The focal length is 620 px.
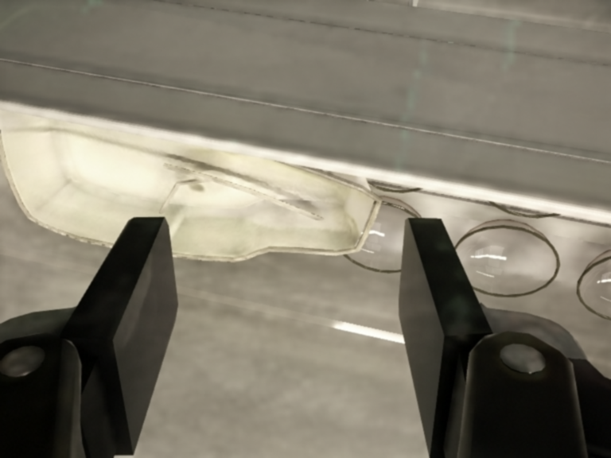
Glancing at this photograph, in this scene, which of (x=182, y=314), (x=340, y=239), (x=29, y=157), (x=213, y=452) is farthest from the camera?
(x=182, y=314)

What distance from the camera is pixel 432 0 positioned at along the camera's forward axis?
1.775ft

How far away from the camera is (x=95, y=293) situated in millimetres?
89

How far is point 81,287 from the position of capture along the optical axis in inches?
13.64

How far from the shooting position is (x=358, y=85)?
182mm

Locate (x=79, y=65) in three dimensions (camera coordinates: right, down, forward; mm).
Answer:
(-68, -49, 188)

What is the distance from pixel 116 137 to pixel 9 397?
0.681ft

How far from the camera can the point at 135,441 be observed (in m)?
0.09

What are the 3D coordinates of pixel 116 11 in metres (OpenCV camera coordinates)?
(-0.064, -0.074, 0.211)

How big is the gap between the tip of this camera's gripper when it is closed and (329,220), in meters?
0.13

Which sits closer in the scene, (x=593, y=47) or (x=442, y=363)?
(x=442, y=363)

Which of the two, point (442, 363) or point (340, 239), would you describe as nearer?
point (442, 363)

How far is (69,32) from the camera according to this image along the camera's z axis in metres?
0.20

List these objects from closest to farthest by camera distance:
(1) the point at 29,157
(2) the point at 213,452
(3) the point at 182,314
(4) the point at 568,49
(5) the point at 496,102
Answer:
(5) the point at 496,102 < (4) the point at 568,49 < (1) the point at 29,157 < (2) the point at 213,452 < (3) the point at 182,314

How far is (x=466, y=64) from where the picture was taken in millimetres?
190

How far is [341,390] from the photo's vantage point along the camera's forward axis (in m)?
0.30

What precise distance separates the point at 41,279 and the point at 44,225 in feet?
0.29

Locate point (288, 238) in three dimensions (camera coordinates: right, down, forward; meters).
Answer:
(-0.007, 0.004, 0.248)

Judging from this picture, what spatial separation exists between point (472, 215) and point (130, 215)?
0.495 ft

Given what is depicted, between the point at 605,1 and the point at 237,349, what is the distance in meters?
0.42

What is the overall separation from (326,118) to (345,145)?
1.2 cm

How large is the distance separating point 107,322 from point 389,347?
25.2 cm

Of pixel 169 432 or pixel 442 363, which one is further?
pixel 169 432

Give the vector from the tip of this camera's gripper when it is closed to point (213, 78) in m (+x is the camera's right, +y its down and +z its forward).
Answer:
(-0.023, -0.050, 0.066)

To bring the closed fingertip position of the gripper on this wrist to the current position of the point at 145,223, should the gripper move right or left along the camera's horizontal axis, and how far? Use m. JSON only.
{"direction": "left", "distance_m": 0.024}

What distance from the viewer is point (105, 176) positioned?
279 mm

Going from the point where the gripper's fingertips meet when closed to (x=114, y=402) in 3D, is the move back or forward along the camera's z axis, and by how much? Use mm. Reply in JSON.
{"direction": "back", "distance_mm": 34}
